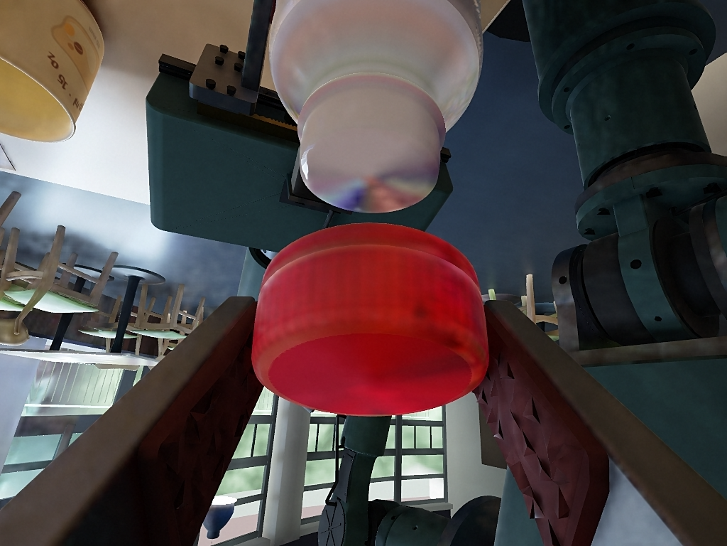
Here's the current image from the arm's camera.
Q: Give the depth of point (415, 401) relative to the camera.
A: 68 millimetres
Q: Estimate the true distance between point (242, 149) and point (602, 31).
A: 389 millimetres
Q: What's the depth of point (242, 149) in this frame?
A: 168 millimetres
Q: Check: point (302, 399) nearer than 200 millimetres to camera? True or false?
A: True
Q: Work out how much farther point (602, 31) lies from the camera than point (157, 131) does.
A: 200 millimetres
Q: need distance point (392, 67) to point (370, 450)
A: 507 millimetres
